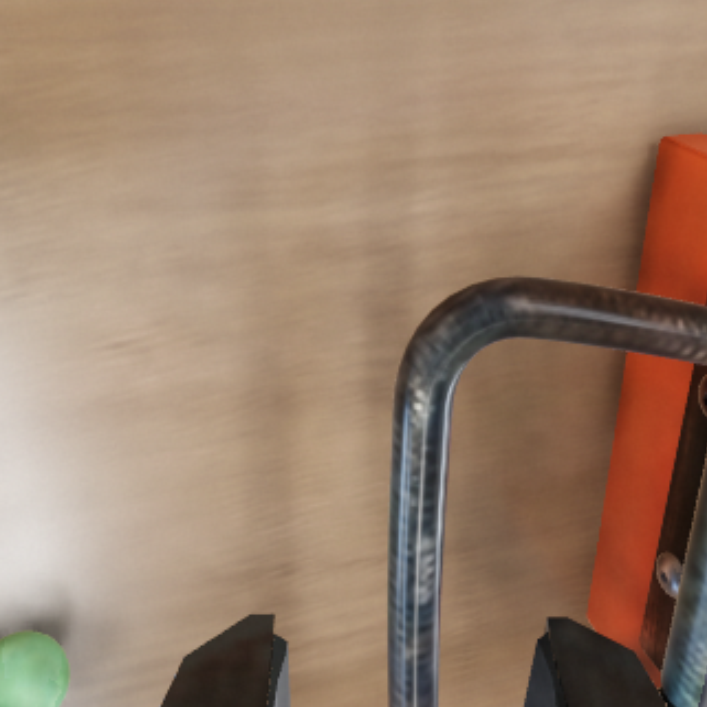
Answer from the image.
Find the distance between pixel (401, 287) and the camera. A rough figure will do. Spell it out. fifteen centimetres
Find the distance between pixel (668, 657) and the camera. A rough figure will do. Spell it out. sixteen centimetres
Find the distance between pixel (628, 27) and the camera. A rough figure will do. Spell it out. fourteen centimetres
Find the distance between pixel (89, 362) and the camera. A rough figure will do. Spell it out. fourteen centimetres
